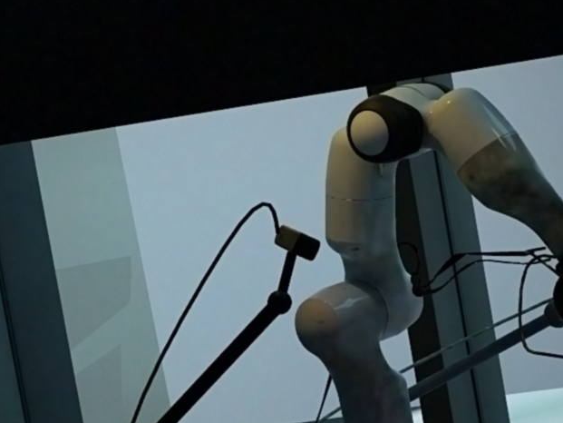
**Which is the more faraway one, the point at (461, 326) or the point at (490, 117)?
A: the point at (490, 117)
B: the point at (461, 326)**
B

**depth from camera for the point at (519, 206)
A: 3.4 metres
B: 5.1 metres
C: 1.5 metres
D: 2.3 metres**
A

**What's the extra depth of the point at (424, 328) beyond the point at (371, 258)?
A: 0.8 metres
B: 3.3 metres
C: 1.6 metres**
A

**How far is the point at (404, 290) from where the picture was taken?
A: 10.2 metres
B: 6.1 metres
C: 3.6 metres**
C

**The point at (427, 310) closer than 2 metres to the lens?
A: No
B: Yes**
A

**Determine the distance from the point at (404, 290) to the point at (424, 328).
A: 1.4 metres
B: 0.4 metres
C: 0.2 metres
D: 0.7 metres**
D

